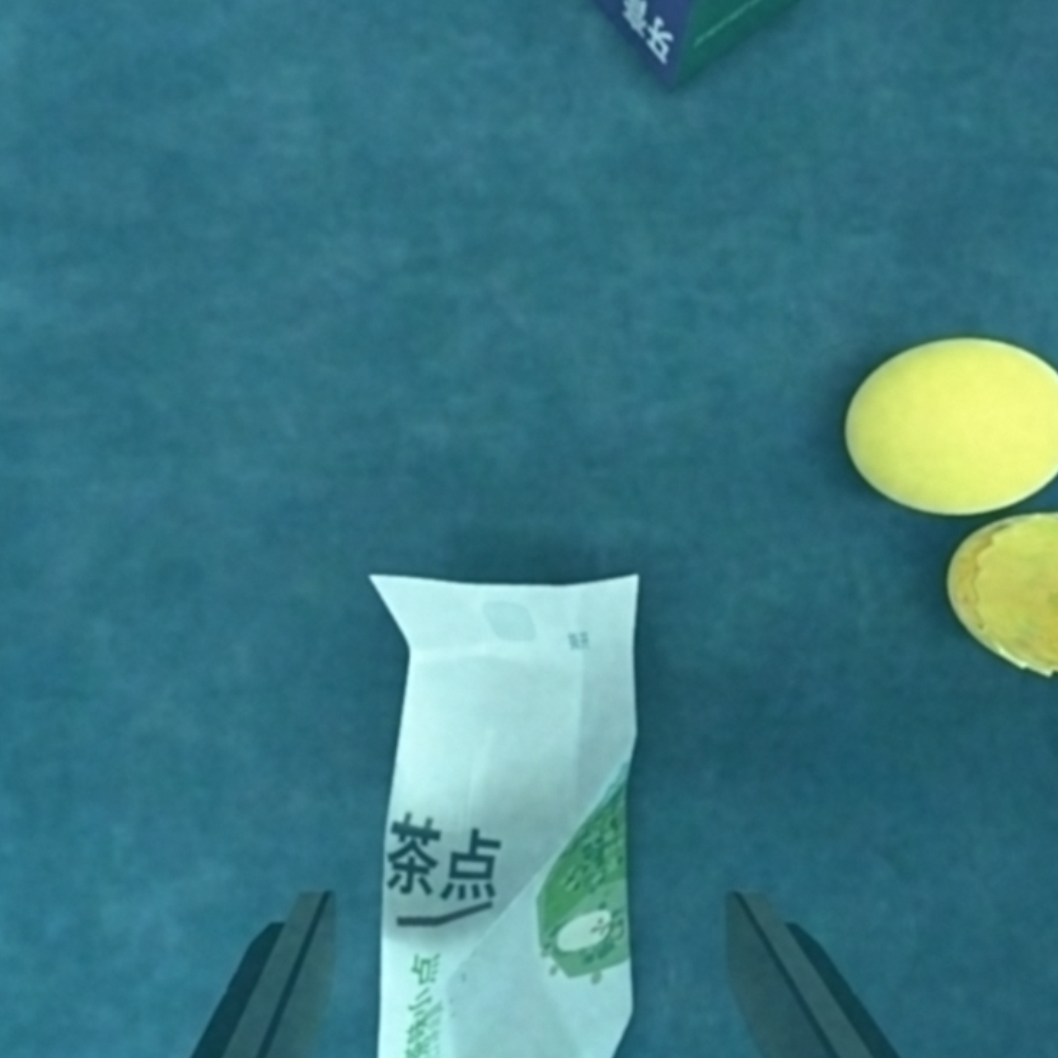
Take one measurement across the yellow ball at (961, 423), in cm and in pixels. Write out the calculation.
Physical span ≈ 4.8 cm
Opposite edges: (961, 338), (961, 513)
Apparent span = 513 - 338 = 175 px
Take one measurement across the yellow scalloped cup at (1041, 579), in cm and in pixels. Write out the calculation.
Physical span ≈ 4.7 cm
Opposite edges: (1038, 514), (1047, 674)
Apparent span = sqrt((1047 - 1038)^2 + (674 - 514)^2) = 160 px
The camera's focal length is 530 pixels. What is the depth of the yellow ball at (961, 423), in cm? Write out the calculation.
Distance from the camera = focal length * physical span / apparent span = 530 * 4.8 / 175 = 14.5 cm
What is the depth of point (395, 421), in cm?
18.2
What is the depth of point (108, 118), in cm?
18.5
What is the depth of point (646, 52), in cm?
18.1
